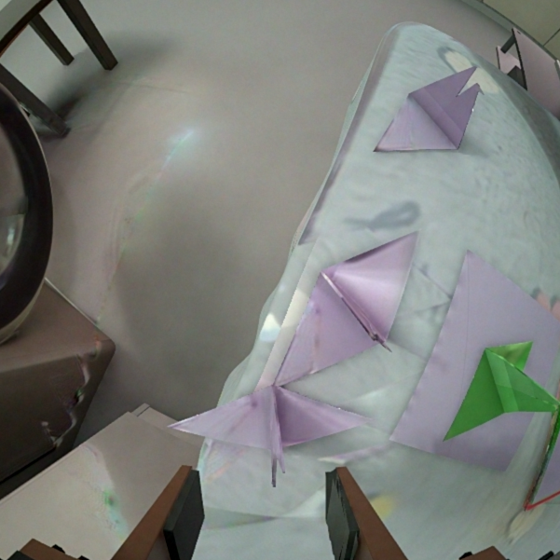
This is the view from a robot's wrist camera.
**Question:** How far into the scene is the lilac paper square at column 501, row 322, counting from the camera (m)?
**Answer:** 0.18

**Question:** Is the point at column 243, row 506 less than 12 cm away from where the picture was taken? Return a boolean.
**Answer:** False

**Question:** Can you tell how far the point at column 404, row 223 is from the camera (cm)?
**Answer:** 19

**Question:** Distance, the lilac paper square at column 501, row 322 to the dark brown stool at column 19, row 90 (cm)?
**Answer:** 110

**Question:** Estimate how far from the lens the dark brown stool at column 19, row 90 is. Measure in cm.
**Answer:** 45

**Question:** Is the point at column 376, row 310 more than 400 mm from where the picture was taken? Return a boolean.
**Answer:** False

